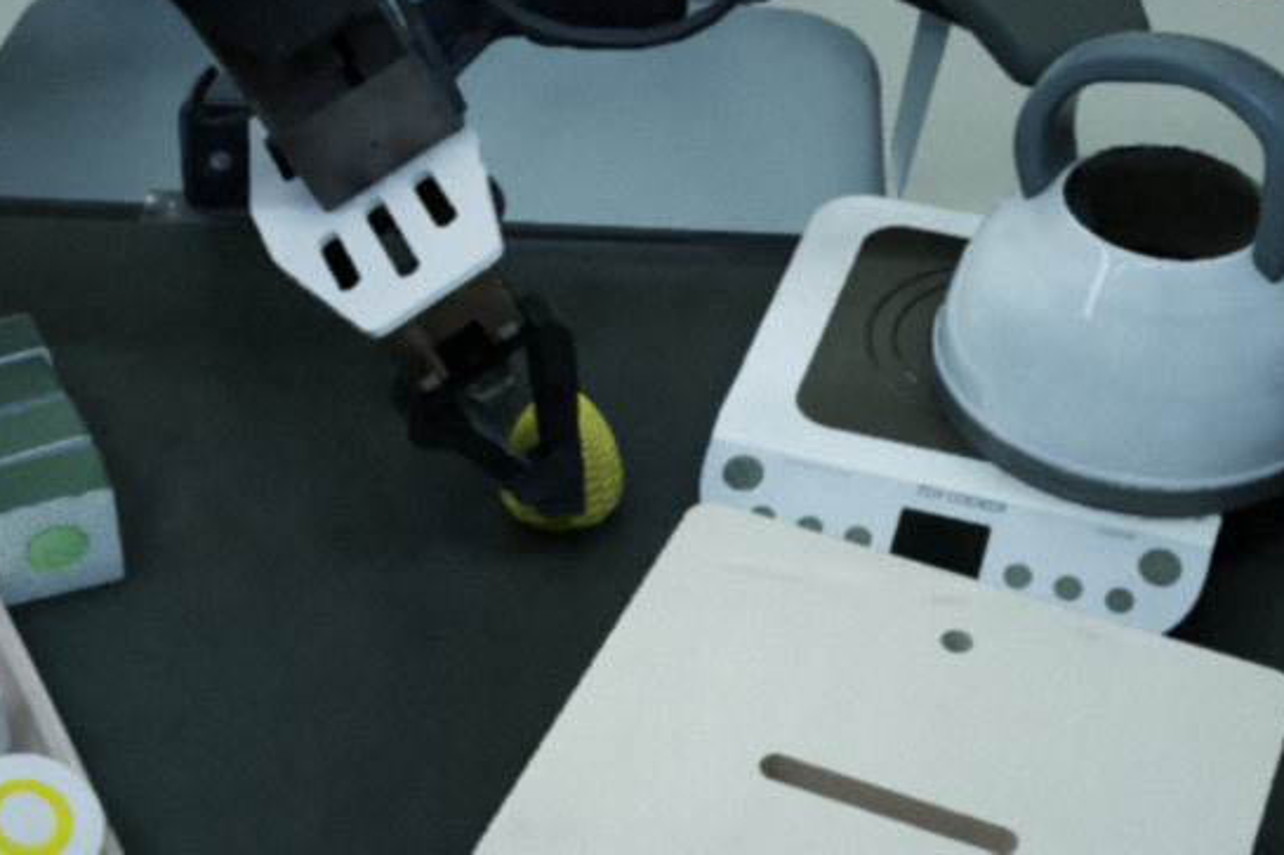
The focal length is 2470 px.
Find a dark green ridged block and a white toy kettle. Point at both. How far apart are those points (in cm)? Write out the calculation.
Dark green ridged block: pixel (36, 370), depth ~ 76.1 cm
White toy kettle: pixel (1188, 312), depth ~ 70.1 cm
Offset in the image plane ~ 34.1 cm
Depth offset = 76.1 - 70.1 = 6.0 cm
Total distance = sqrt(offset in the image plane**2 + depth offset**2) = sqrt(34.1**2 + 6.0**2) = 34.6 cm
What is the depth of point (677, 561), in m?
0.591
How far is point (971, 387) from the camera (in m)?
0.736
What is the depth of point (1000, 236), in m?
0.739
